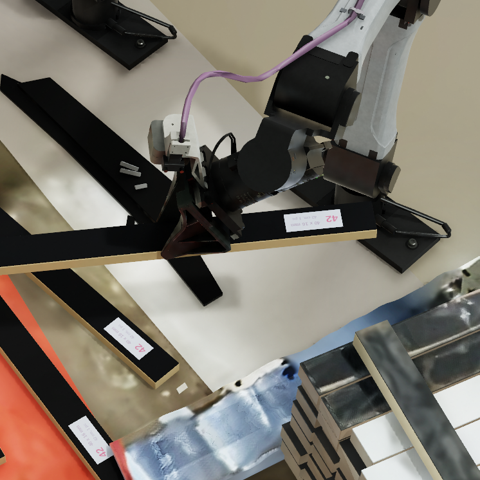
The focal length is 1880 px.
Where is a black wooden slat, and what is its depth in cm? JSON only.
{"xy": [143, 237], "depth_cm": 204.6}
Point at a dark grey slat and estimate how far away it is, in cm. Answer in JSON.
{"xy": [403, 381], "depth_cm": 194.1}
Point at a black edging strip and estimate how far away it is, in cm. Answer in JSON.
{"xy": [84, 130], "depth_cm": 245.7}
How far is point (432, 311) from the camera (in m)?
2.024
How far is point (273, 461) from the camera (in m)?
2.148
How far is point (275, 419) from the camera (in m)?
2.161
